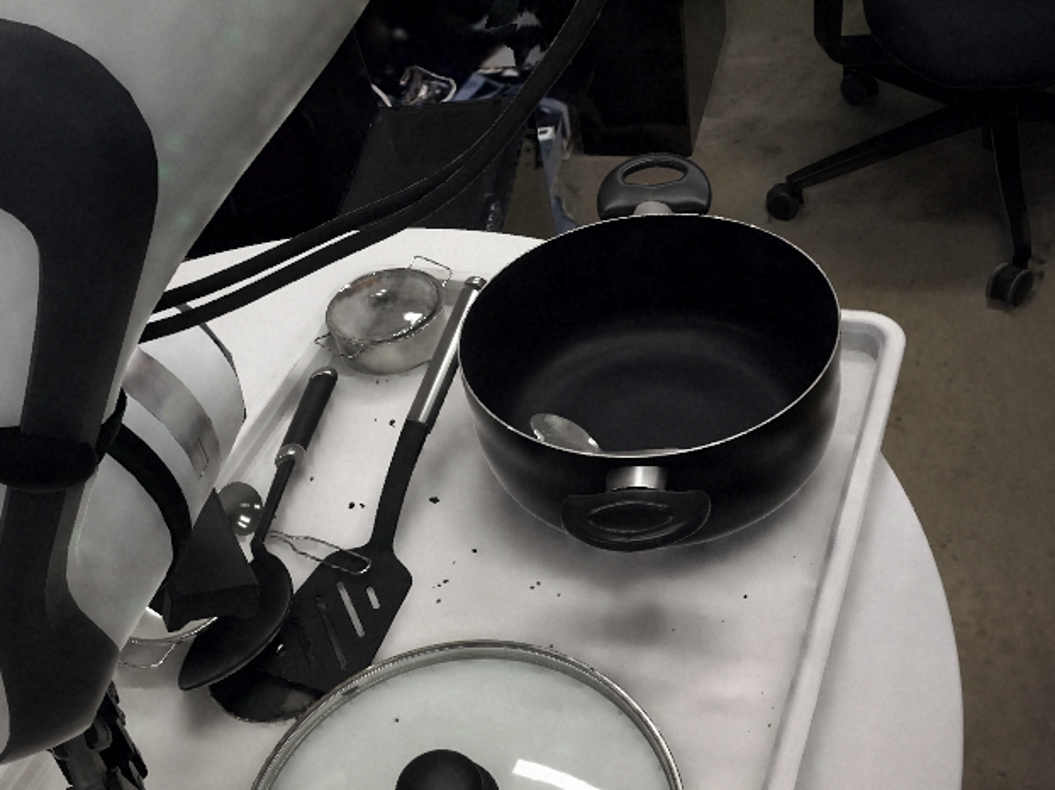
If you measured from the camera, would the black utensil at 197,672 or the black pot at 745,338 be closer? the black utensil
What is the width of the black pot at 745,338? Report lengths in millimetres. ~259 mm
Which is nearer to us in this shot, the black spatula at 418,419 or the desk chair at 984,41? the black spatula
